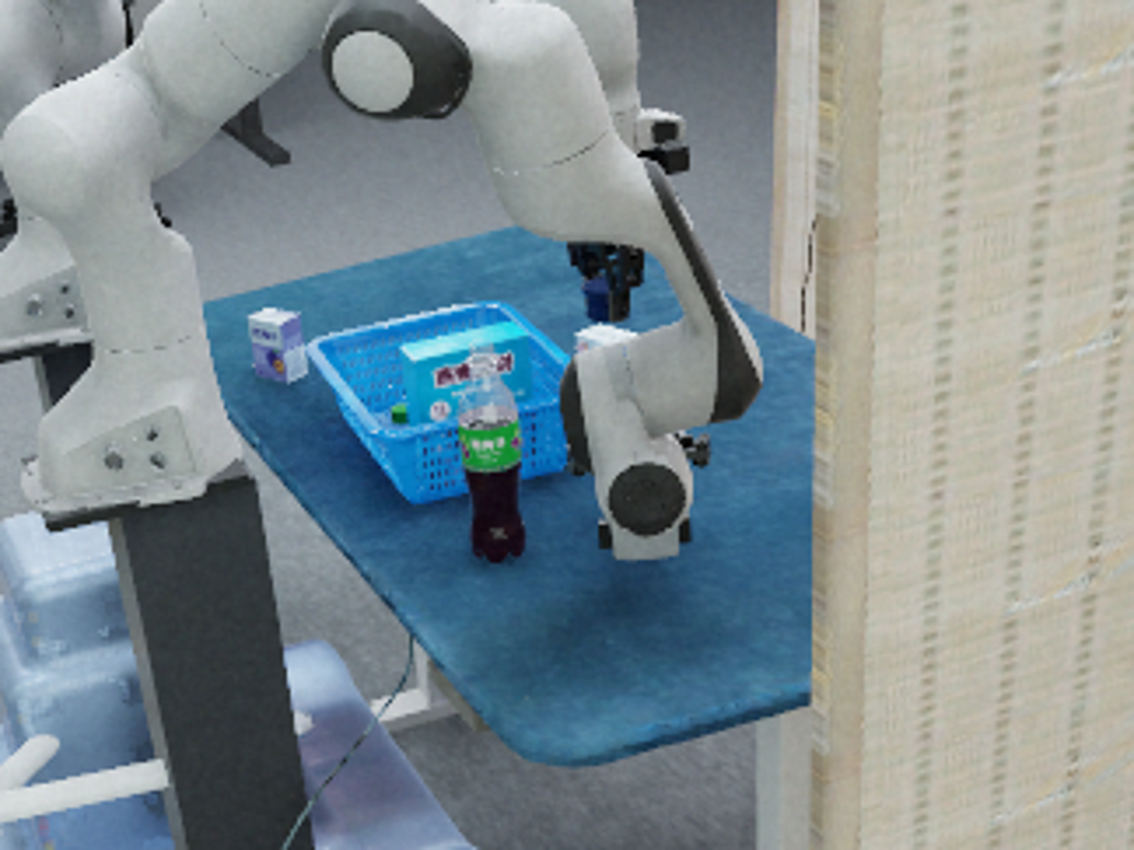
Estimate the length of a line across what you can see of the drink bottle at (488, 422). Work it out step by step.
Real span ≈ 23.9 cm
Edges: (483, 339), (498, 563)
Span in pixels = √((498 - 483)² + (563 - 339)²) = 225 px
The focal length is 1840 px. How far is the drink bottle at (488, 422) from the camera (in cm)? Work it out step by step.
Depth = focal length · real span / span in pixels = 1840 · 23.9 / 225 = 195.4 cm
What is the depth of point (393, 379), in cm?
232.4
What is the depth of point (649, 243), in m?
1.564
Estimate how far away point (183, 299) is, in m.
1.742
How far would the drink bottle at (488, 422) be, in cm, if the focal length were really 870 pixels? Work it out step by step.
Depth = focal length · real span / span in pixels = 870 · 23.9 / 225 = 92.4 cm
